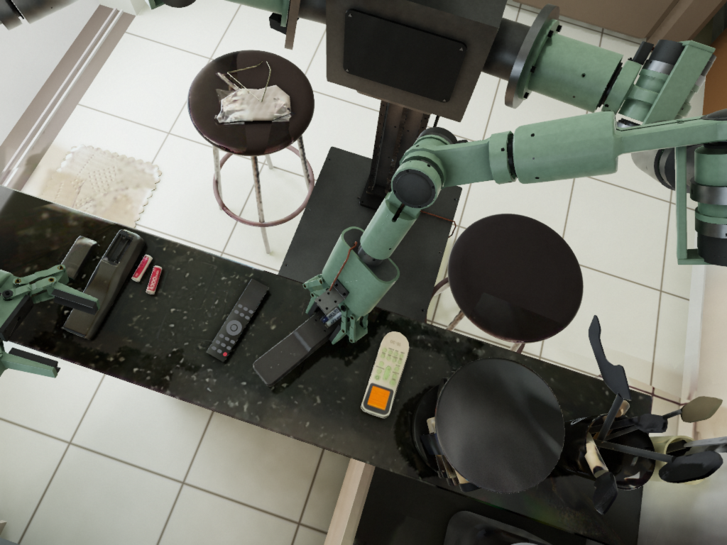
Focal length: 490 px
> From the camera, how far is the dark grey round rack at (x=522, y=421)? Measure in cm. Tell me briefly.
It's 64.3 centimeters away.
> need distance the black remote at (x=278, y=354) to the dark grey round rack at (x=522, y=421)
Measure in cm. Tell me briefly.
38.0 centimeters or so.
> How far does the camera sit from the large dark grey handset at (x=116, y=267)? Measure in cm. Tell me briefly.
Around 85.6 centimeters.
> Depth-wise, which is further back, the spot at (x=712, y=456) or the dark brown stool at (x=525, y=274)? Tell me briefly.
It would be the dark brown stool at (x=525, y=274).
